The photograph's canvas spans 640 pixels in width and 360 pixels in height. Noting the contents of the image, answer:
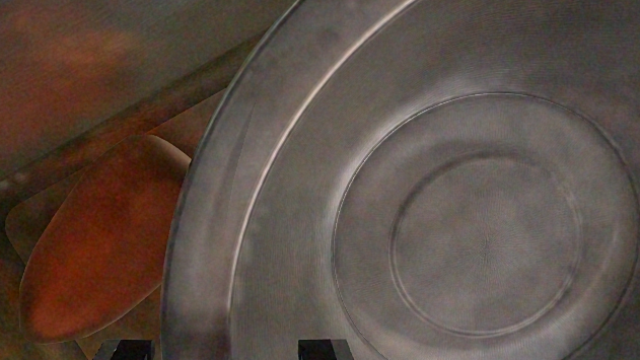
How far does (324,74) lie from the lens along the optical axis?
14.8 centimetres

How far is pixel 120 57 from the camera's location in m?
0.13

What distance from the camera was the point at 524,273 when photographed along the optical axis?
0.28 m

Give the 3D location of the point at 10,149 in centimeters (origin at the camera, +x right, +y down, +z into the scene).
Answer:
(-11.2, -1.1, 16.3)

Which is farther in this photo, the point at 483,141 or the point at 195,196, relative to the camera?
the point at 483,141

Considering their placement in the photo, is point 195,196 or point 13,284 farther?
point 13,284

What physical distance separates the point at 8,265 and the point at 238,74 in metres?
0.19

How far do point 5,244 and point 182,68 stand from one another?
14.0 cm

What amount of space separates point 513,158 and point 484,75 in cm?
4.7

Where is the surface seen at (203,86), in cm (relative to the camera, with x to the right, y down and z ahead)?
(-5.9, -4.6, 23.7)

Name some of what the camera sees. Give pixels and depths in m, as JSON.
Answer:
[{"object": "orange carrot scrap", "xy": [78, 258], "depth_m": 0.195}]

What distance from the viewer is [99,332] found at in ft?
0.83

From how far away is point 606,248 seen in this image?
11.07 inches

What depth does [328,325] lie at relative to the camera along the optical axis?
0.842 feet

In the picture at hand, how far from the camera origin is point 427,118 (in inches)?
10.11

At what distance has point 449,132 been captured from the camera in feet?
0.85

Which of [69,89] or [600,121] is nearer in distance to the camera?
[69,89]

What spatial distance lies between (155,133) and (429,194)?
144 mm
